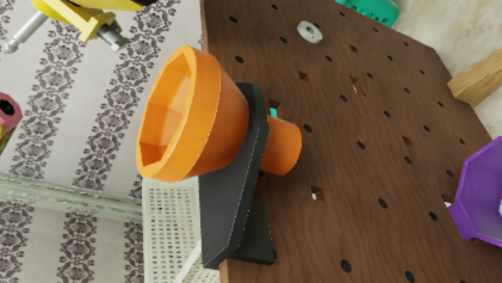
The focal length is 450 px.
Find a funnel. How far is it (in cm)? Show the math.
Position in the image: (203, 103)
Edges: (174, 182), (215, 59)
Apparent size = sqrt((215 - 174)^2 + (182 - 59)^2) = 130 px
Real size ≈ 4.8 cm
Distance = focal length * real size / apparent size = 450 * 4.8 / 130 = 16.6 cm
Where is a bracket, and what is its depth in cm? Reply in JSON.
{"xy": [221, 228], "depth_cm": 16.8}
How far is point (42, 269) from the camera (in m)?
0.846
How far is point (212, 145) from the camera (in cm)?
15.9
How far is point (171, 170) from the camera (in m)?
0.159
